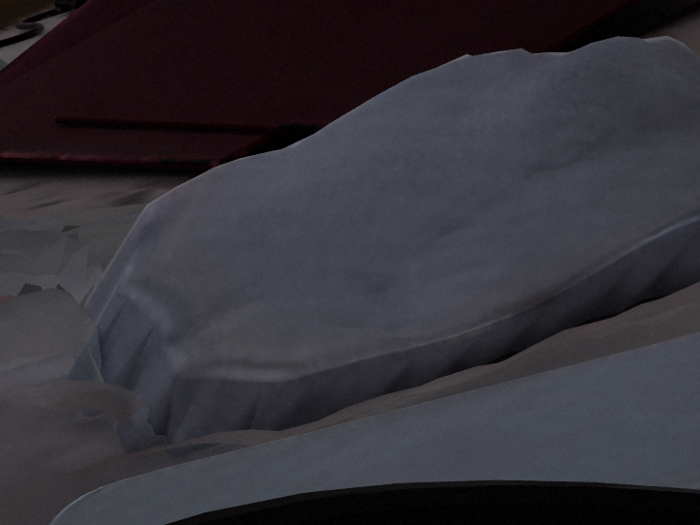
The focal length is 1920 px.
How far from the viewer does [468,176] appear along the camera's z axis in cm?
41.6

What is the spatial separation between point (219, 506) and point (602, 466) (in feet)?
0.223

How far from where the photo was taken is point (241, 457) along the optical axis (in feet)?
1.113

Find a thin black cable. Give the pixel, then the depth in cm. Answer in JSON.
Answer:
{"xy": [37, 29], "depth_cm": 132.1}

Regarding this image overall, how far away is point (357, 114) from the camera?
44.7 cm

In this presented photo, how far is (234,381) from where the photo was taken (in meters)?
0.375

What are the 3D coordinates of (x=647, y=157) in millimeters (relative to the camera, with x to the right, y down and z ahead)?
(63, -22, 406)

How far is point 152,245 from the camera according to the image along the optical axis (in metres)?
0.434

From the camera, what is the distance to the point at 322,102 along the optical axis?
25.82 inches

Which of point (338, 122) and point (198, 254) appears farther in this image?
point (338, 122)

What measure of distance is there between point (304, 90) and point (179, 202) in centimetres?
23.8

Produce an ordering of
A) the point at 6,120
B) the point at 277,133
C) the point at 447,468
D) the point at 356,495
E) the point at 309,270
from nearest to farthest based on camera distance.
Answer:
1. the point at 356,495
2. the point at 447,468
3. the point at 309,270
4. the point at 277,133
5. the point at 6,120

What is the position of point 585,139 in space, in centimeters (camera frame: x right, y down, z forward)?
(5.1, -2.7, 41.8)

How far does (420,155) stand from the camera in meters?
0.425

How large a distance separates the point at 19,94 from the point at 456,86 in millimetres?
446

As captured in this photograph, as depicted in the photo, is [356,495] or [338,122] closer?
[356,495]

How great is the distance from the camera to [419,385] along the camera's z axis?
37.5cm

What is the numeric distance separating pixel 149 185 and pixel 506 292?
1.018 ft
